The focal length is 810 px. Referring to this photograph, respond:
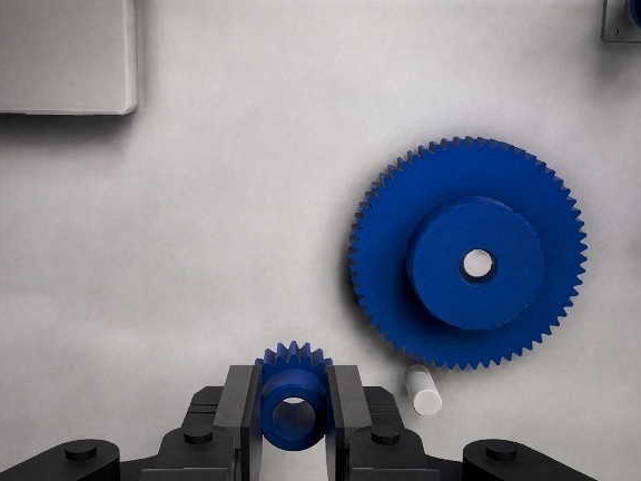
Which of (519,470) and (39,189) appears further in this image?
(39,189)

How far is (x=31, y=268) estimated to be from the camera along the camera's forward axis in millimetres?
222

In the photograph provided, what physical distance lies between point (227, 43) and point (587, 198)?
0.10 metres

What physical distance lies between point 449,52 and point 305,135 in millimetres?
43

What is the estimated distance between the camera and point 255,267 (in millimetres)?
224

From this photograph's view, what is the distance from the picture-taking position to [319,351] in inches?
7.55

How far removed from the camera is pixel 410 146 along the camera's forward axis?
0.22 metres

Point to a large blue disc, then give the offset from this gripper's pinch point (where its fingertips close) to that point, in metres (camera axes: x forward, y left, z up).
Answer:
[539,278], offset (0.031, -0.061, 0.029)

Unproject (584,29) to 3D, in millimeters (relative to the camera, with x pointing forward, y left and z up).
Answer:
(213, -69, 55)

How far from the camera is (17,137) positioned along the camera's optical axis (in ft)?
0.70

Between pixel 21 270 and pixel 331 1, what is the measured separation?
4.37 inches

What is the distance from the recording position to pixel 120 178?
0.22 meters

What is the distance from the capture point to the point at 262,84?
0.21m

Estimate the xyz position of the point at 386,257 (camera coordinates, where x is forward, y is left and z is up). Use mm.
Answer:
(214, -17, -5)

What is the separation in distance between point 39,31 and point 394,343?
0.12 metres

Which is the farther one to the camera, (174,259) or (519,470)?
(174,259)

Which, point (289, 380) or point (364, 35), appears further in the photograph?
point (364, 35)

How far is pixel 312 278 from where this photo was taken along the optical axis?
22.5 cm
